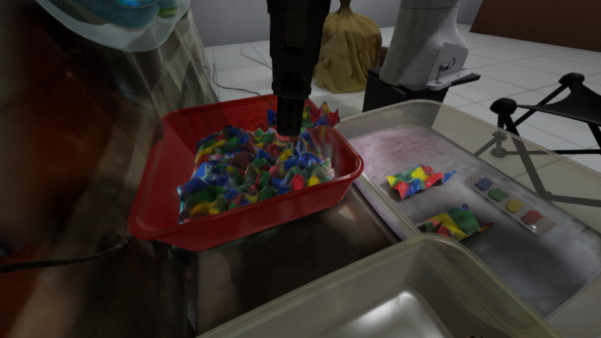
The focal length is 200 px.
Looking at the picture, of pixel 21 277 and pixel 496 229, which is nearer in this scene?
pixel 21 277

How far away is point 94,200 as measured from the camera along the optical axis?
13.9 centimetres

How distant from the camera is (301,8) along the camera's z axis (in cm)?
8.9

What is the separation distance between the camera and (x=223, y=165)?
0.24m

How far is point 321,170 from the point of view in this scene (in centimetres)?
22.8

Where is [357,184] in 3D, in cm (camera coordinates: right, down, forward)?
(6.9, 1.9, 23.5)

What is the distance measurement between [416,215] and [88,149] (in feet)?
0.93

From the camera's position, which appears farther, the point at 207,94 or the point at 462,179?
the point at 207,94

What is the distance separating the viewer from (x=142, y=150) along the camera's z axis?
20.7cm

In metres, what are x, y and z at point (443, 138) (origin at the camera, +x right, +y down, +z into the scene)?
(0.217, -0.045, 0.288)

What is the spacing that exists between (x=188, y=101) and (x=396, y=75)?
18.64 inches

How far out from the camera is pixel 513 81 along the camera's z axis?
111.8cm

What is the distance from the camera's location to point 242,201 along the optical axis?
0.667 feet

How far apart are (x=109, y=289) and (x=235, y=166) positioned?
5.80 inches

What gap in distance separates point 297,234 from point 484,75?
66.35 inches

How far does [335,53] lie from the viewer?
1.06 m

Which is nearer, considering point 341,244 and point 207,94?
point 341,244
